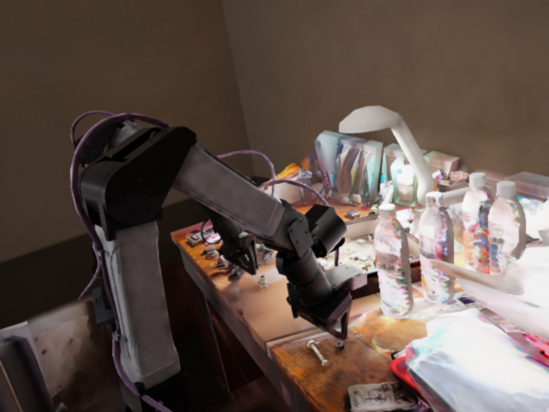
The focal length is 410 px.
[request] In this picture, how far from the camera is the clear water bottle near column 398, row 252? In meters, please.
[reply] Roughly 0.766 m.
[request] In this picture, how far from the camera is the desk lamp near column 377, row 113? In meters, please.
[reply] Roughly 0.893 m.
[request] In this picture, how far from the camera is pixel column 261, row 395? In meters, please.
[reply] Roughly 1.737 m.
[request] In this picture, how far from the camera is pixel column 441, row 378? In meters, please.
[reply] Roughly 0.572 m.
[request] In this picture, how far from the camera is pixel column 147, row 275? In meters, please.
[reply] Roughly 0.469 m.
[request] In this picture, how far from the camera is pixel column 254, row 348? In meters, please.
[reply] Roughly 0.969 m.
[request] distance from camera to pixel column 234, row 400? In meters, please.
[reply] It's about 1.735 m away.
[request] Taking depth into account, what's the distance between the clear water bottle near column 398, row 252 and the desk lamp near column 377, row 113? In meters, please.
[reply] Approximately 0.312 m.
